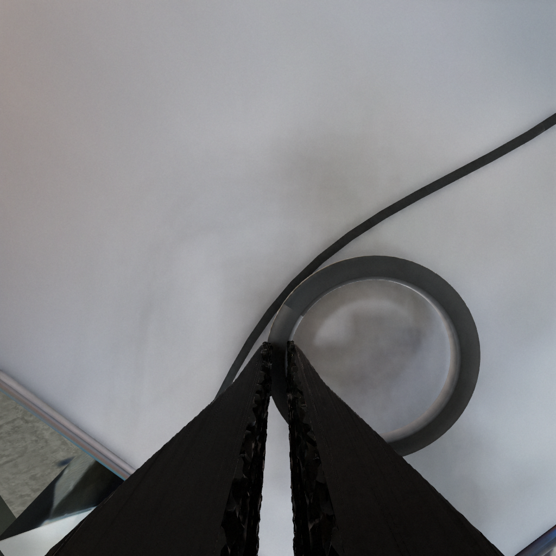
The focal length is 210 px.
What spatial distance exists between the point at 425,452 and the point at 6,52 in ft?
1.13

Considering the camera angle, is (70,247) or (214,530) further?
(70,247)

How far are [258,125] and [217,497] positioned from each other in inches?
5.64

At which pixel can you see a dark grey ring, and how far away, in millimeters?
[374,266], 91 millimeters

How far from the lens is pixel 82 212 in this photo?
0.12m

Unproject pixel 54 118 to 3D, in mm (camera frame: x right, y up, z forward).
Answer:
(-120, 86, 111)

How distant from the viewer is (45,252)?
0.12 meters

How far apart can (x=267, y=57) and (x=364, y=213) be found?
98 millimetres

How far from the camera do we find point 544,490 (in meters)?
0.15

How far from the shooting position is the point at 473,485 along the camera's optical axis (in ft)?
0.50

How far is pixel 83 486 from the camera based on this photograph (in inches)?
38.74

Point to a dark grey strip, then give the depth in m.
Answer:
(323, 258), 0.124 m

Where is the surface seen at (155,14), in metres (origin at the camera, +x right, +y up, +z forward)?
(-0.063, 0.134, 0.106)

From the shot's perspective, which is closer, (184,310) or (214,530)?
(214,530)

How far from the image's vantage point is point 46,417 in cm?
13.2

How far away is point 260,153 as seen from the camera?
0.12 m

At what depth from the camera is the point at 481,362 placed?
5.45 inches

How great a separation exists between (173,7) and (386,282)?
18.6 cm

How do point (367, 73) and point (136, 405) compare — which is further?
point (136, 405)
